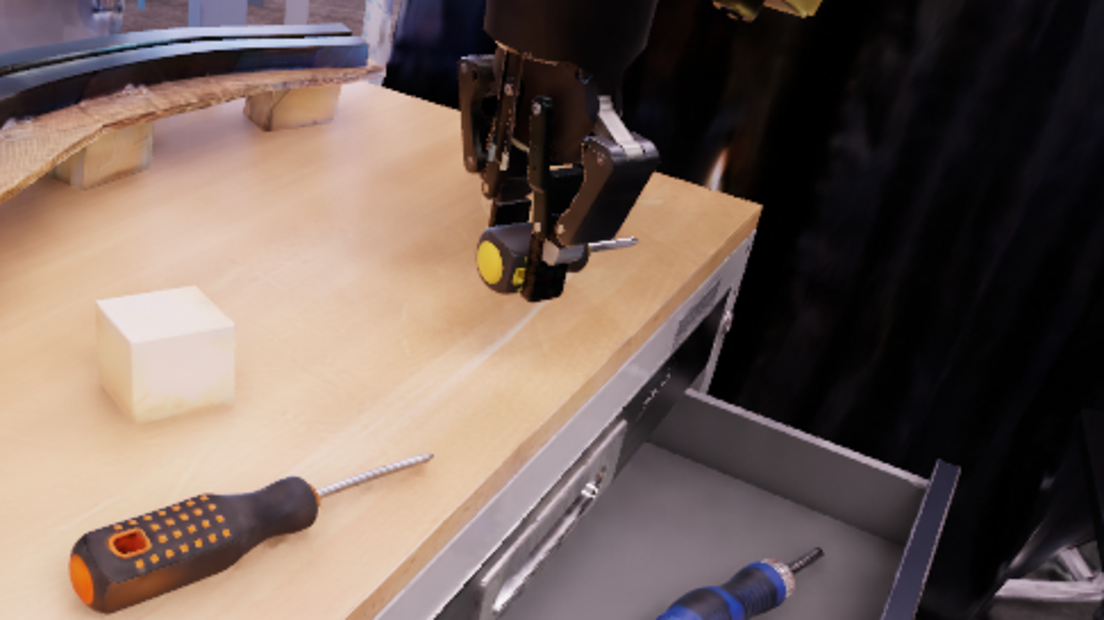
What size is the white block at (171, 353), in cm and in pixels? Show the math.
Real size ≈ 6.9 cm
Opposite edges: (97, 365), (233, 344)
Size in pixels = √((233 − 97)² + (365 − 344)²) = 138 px
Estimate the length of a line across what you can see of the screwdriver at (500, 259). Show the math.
Real size ≈ 3.5 cm
Opposite edges: (494, 290), (508, 224)
Size in pixels = √((508 − 494)² + (290 − 224)²) = 67 px
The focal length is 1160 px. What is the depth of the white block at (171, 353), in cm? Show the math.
Distance = focal length × real size / size in pixels = 1160 × 6.9 / 138 = 58.0 cm
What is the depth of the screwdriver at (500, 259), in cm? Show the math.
Distance = focal length × real size / size in pixels = 1160 × 3.5 / 67 = 60.6 cm
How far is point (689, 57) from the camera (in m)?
1.436
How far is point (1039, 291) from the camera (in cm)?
162.5
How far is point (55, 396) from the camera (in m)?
0.559
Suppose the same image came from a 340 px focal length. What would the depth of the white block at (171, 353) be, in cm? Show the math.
Distance = focal length × real size / size in pixels = 340 × 6.9 / 138 = 17.0 cm
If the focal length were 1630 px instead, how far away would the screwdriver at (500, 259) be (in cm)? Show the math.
Distance = focal length × real size / size in pixels = 1630 × 3.5 / 67 = 85.1 cm
